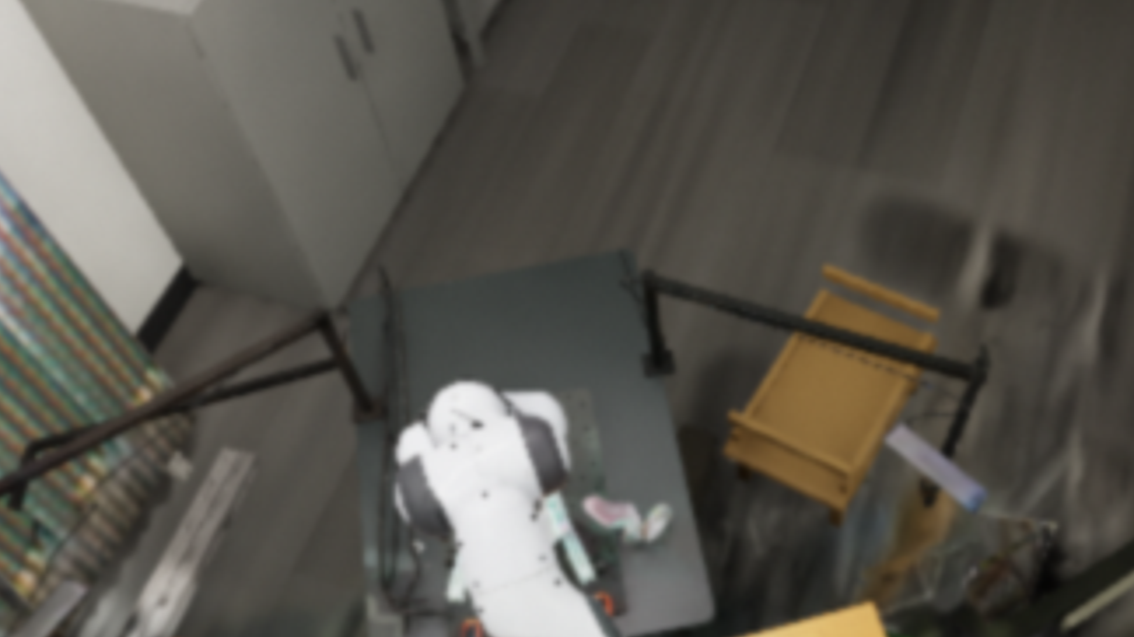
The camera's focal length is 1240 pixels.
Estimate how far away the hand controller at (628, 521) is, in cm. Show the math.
Real size ~ 13.2 cm
Edge pixels: (591, 517), (664, 525)
Apparent size = sqrt((664 - 591)**2 + (525 - 517)**2) = 73 px
Distance from the camera = focal length * real size / apparent size = 1240 * 13.2 / 73 = 224.2 cm
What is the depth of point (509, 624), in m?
1.430
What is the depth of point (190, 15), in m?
2.527
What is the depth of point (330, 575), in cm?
300.7
